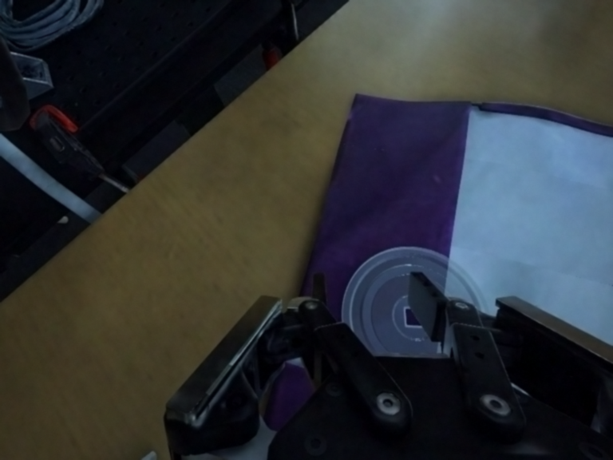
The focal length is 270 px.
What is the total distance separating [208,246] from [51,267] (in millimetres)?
141

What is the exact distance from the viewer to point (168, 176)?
0.253 metres

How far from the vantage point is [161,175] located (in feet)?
0.834

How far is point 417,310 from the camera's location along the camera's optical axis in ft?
0.491

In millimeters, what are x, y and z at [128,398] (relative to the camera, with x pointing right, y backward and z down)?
(-130, -200, 123)

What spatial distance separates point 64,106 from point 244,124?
18.9cm

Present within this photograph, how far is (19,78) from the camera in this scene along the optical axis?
0.153 ft

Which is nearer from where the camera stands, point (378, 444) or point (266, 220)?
point (378, 444)

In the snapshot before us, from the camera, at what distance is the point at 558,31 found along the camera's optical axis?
0.259m

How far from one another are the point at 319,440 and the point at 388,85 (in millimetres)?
282

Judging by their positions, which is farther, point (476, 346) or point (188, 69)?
point (188, 69)

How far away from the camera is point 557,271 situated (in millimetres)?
193

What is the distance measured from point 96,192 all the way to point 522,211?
4.587ft

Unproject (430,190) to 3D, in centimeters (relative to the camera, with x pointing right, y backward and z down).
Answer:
(9.8, -21.4, -3.1)

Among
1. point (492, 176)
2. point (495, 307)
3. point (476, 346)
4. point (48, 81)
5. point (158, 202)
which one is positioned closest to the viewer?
point (476, 346)

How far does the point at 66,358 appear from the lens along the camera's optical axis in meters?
0.212

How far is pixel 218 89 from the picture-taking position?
1.237 metres
